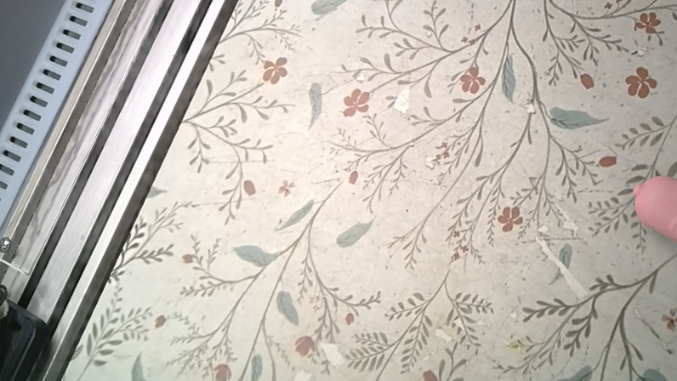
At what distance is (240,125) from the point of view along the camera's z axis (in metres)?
0.570

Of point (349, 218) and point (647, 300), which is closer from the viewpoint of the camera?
point (647, 300)

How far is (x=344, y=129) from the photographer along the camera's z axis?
543 millimetres

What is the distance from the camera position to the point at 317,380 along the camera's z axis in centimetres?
51.2

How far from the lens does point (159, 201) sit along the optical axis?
57.9 cm

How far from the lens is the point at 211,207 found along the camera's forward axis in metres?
0.564

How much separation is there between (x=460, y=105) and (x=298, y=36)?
122 mm

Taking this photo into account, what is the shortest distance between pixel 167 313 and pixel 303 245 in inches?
4.03

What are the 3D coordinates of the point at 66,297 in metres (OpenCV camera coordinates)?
(-0.188, 0.074, 0.598)

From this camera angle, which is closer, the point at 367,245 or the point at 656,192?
the point at 656,192

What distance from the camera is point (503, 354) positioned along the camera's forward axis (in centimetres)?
47.8

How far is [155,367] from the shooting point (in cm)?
55.2

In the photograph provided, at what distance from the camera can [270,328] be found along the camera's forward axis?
53.0 cm

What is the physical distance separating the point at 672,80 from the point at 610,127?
4.2cm

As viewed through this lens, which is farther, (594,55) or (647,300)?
(594,55)

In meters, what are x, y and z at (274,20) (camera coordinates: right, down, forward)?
(-0.043, -0.113, 0.579)

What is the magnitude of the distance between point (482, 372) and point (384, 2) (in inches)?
9.41
